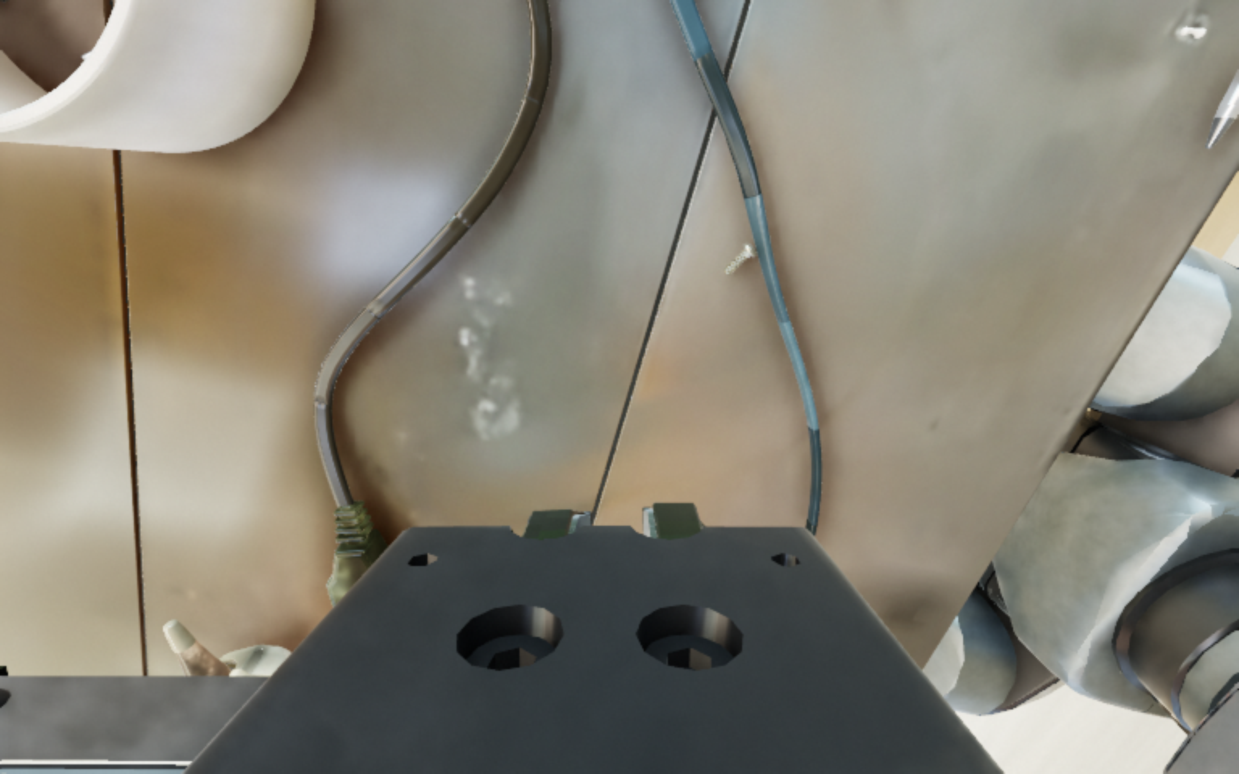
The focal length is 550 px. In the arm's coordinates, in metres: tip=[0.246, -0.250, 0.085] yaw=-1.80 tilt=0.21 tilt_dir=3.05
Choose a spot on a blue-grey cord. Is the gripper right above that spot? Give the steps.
Blue-grey cord: pixel (709, 62)
Spot straight below the gripper: (611, 420)
Gap right in the image ≈ 0.024 m
Gap up in the image ≈ 0.098 m
Image right, in the arm's axes = (cos(yaw), sin(yaw)) = (cos(-1.80), sin(-1.80)) = (-0.227, -0.974)
Image up, in the arm's axes = (-sin(yaw), cos(yaw)) = (0.974, -0.227)
Move = gap right × image right + gap up × image up = 0.024 × (-0.227, -0.974) + 0.098 × (0.974, -0.227) = (0.090, -0.046) m
Goal = tip + move = (0.246, -0.250) + (0.090, -0.046) = (0.336, -0.296) m
Distance to move = √(0.090² + (-0.046)²) = 0.101 m
Lined up (within 0.02 m)? 0.101 ≥ 0.02, so no
